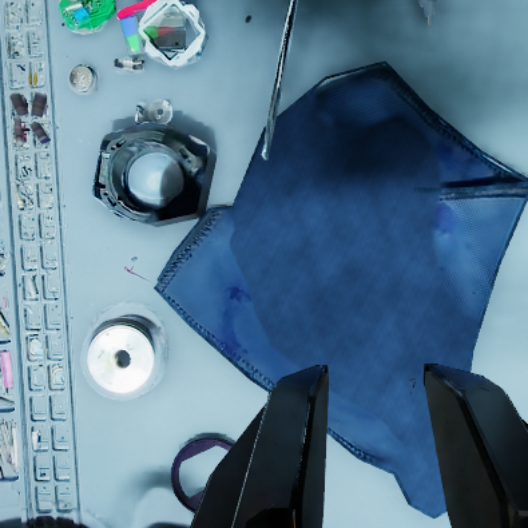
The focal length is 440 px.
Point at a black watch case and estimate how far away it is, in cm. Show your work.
Pixel: (179, 170)
Edge pixels: (97, 162), (211, 185)
Apparent size = √((211 - 97)² + (185 - 162)²) = 116 px
True size ≈ 4.7 cm
Depth = focal length · true size / apparent size = 440 · 4.7 / 116 = 17.8 cm
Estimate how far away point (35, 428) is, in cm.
19.4
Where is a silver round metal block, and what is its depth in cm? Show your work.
Pixel: (118, 381)
Edge pixels: (85, 376), (162, 338)
Apparent size = √((162 - 85)² + (376 - 338)²) = 86 px
True size ≈ 3.5 cm
Depth = focal length · true size / apparent size = 440 · 3.5 / 86 = 17.9 cm
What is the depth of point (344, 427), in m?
0.184
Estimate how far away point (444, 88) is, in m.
0.184
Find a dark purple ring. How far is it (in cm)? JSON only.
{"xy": [175, 483], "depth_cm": 18.9}
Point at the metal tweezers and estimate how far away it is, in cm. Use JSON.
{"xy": [266, 147], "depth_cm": 14.0}
